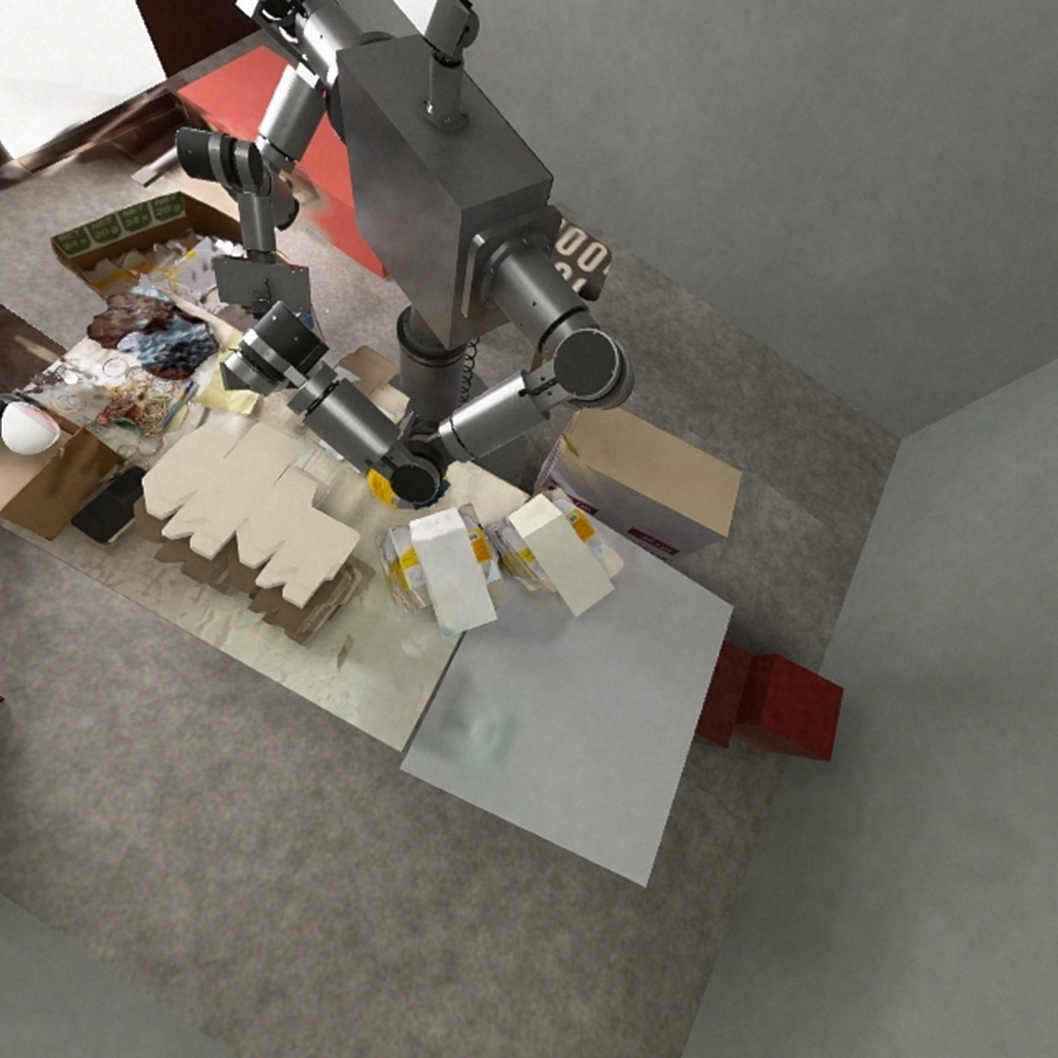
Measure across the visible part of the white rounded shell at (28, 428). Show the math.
True span ≈ 8.6 cm
Endpoints: (17, 452), (39, 408)
Span in the image = √((39 - 17)² + (452 - 408)²) = 49 px
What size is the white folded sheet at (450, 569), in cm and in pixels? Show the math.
True span ≈ 25.0 cm
Endpoints: (432, 514), (470, 628)
Span in the image = √((470 - 432)² + (628 - 514)²) = 120 px
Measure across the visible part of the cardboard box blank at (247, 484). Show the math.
True span ≈ 37.5 cm
Endpoints: (175, 445), (356, 543)
Span in the image = √((356 - 175)² + (543 - 445)²) = 206 px
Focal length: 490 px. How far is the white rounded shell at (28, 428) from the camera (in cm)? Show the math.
Distance = focal length · true span / span in the image = 490 · 8.6 / 49 = 86.0 cm
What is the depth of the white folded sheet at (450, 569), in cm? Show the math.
Distance = focal length · true span / span in the image = 490 · 25.0 / 120 = 102.1 cm
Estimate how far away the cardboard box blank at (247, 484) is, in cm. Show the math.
Distance = focal length · true span / span in the image = 490 · 37.5 / 206 = 89.2 cm
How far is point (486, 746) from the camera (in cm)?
100.8
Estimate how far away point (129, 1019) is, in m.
1.300
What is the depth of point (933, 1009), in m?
1.144
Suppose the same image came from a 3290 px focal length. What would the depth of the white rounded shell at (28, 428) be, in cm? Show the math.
Distance = focal length · true span / span in the image = 3290 · 8.6 / 49 = 577.4 cm
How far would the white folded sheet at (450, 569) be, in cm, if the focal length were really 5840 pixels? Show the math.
Distance = focal length · true span / span in the image = 5840 · 25.0 / 120 = 1216.7 cm
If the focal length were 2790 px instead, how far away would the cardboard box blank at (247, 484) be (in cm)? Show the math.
Distance = focal length · true span / span in the image = 2790 · 37.5 / 206 = 507.9 cm
